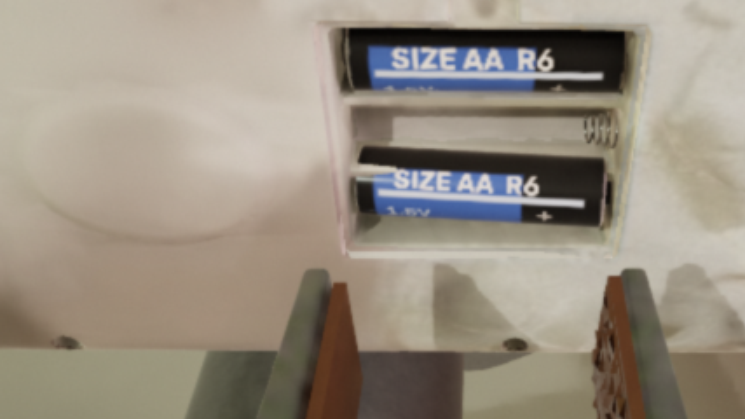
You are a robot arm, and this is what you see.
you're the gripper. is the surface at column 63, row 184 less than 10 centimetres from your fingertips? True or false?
True
